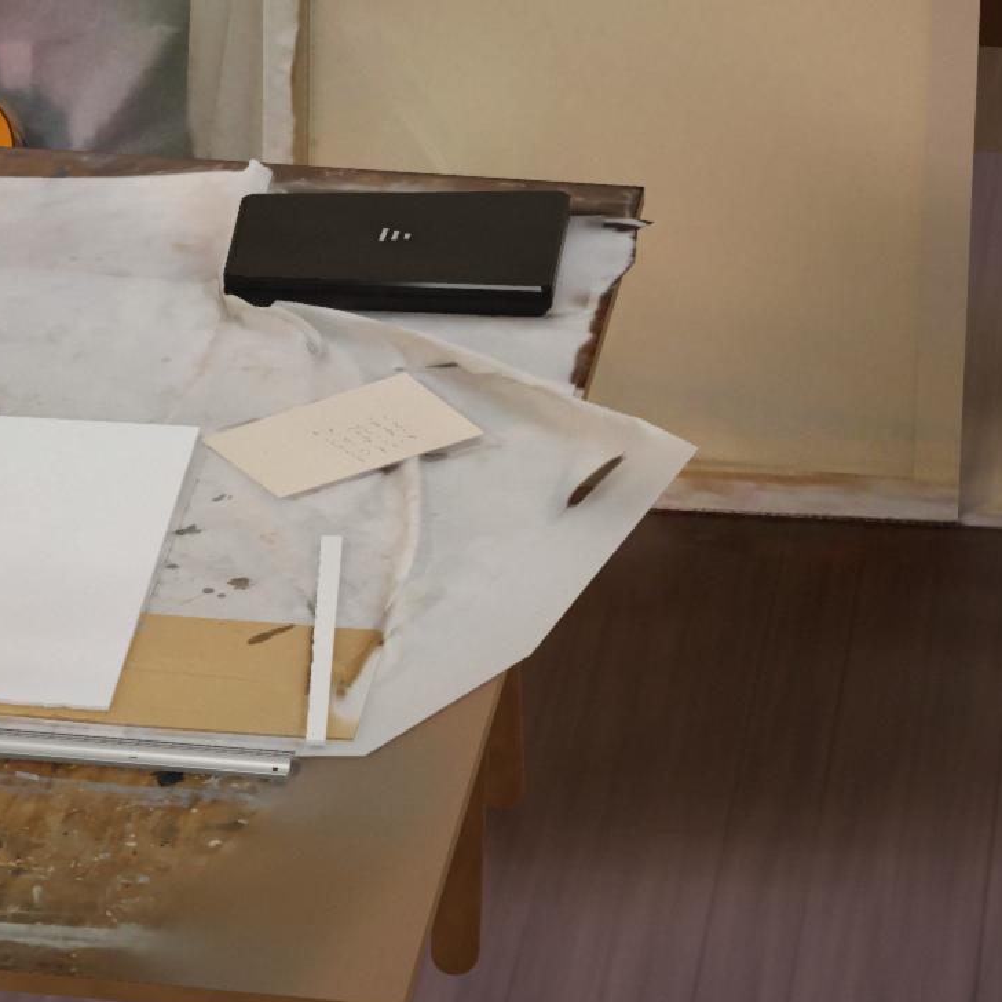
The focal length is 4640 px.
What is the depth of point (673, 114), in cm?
563.5
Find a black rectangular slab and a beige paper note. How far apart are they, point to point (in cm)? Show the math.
Black rectangular slab: pixel (318, 238), depth ≈ 467.6 cm
Beige paper note: pixel (278, 464), depth ≈ 432.3 cm
Offset in the image plane ≈ 23.5 cm
Depth offset = 467.6 - 432.3 = 35.3 cm
Distance = √(offset in the image plane² + depth offset²) = √(23.5² + 35.3²) = 42.4 cm
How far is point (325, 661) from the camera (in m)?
4.001
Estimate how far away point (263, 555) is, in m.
4.179
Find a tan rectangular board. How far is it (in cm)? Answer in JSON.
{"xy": [245, 655], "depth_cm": 401.9}
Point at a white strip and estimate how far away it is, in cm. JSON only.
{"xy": [328, 640], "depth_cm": 403.1}
